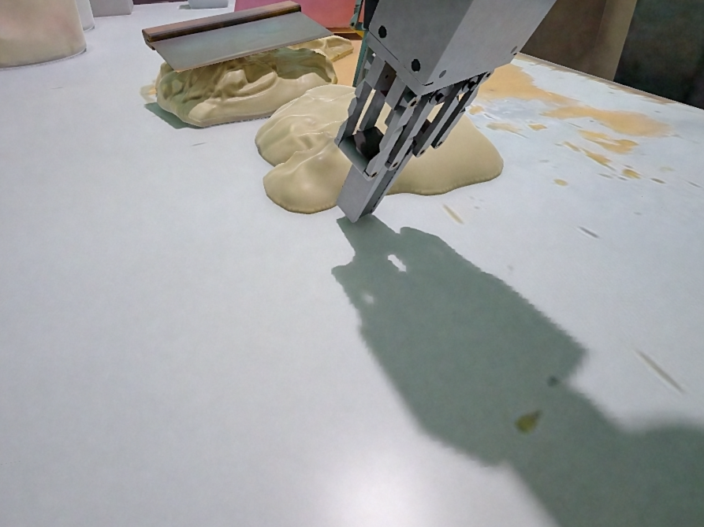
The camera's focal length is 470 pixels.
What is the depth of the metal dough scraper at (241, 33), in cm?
58.2
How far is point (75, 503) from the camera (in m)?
0.177
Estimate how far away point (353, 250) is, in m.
0.310
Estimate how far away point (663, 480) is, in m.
0.178
